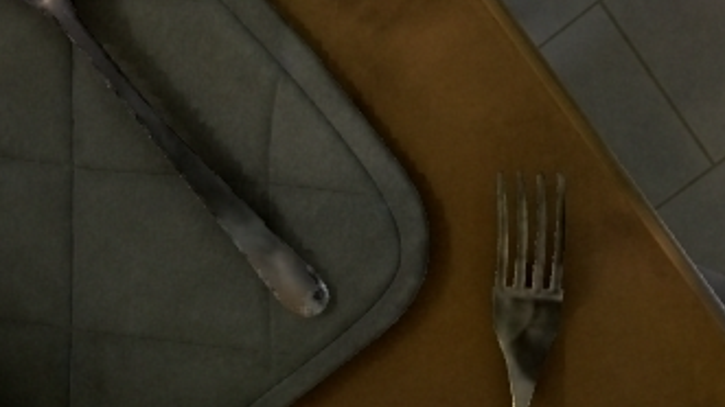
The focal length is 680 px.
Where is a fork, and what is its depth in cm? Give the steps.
Position in the image: (535, 327)
Endpoints: (493, 321), (560, 323)
Apparent size = sqrt((560 - 493)**2 + (323 - 321)**2) = 67 px
True size ~ 2.1 cm
Depth = focal length * true size / apparent size = 680 * 2.1 / 67 = 21.3 cm
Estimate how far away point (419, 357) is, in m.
0.220
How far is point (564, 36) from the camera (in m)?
1.049
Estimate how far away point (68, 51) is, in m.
0.198
